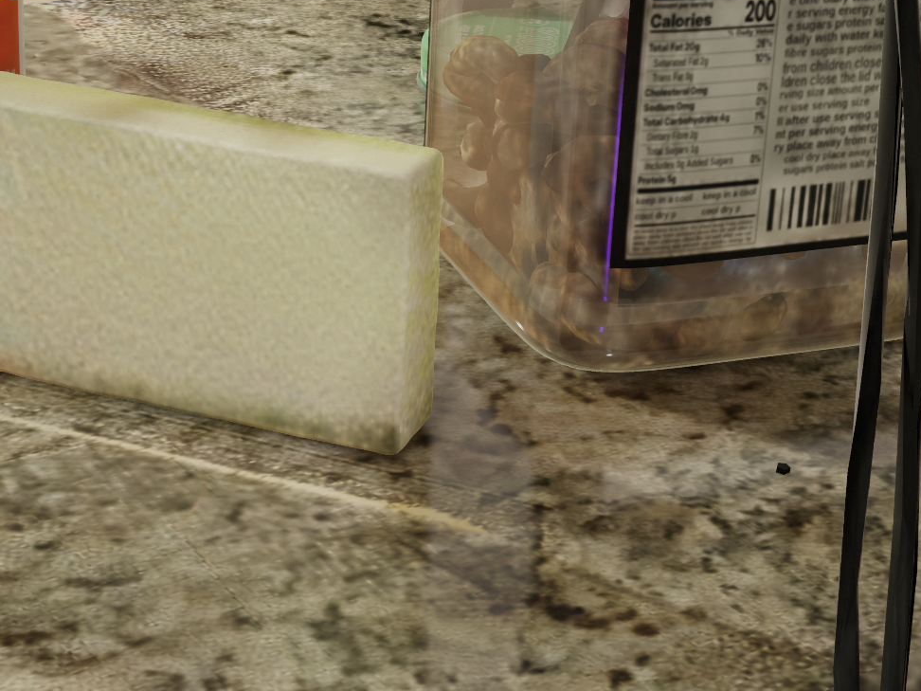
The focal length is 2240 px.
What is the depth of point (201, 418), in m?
0.511
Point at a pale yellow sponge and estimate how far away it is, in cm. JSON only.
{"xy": [305, 258], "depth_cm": 48.9}
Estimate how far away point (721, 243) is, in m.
0.536
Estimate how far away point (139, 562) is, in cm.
45.0
